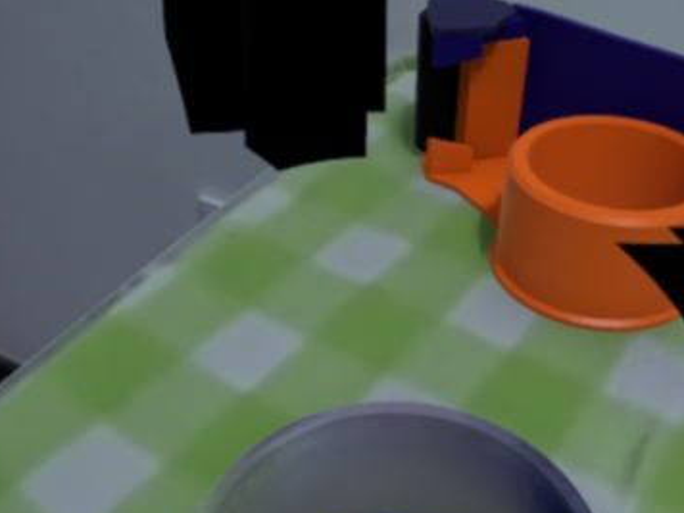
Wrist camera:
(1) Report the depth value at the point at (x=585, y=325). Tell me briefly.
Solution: 0.271 meters, roughly.
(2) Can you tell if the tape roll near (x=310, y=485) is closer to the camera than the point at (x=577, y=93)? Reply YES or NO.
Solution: YES
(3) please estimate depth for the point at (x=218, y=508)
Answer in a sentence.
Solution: It's about 0.165 meters away.
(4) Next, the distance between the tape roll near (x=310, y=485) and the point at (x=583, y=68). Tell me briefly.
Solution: Close to 0.208 meters.
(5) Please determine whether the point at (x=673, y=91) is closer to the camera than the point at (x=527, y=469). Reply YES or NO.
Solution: NO
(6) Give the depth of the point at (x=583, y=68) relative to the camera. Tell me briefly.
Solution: 0.321 meters.
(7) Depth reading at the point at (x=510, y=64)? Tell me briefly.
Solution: 0.336 meters.
